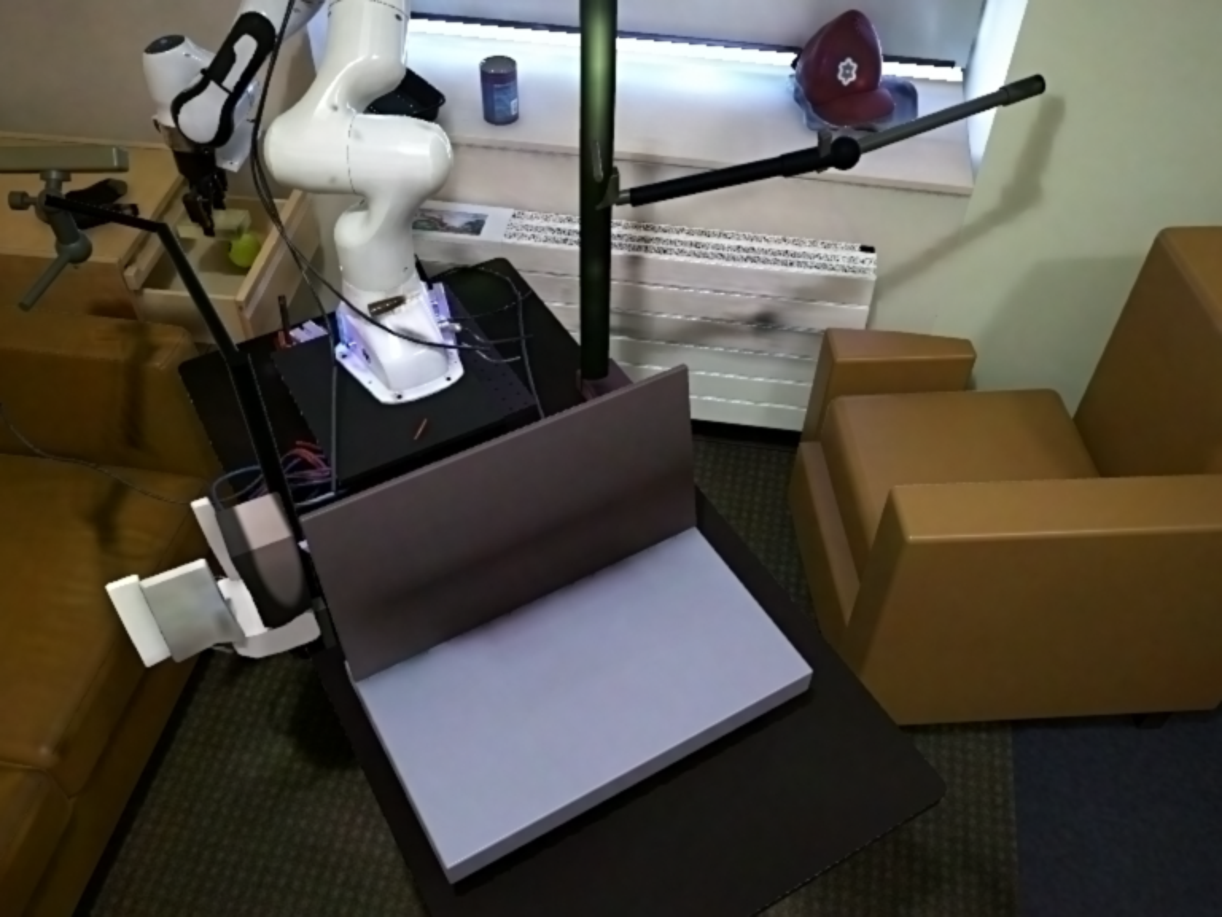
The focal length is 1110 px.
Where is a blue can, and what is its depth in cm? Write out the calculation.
Position in the image: (505, 69)
Endpoints: (497, 55), (501, 125)
Span in pixels = √((501 − 497)² + (125 − 55)²) = 70 px
Actual span ≈ 13.4 cm
Depth = focal length × actual span / span in pixels = 1110 × 13.4 / 70 = 212.5 cm
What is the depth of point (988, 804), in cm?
210.9
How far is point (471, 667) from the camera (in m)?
1.309
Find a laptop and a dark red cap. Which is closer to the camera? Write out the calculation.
Laptop: pixel (527, 596), depth ≈ 136.0 cm
Dark red cap: pixel (828, 72), depth ≈ 222.6 cm
Comparison: 136.0 < 222.6
Answer: laptop
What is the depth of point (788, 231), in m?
2.284
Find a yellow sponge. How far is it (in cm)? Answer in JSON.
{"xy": [229, 228], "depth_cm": 203.5}
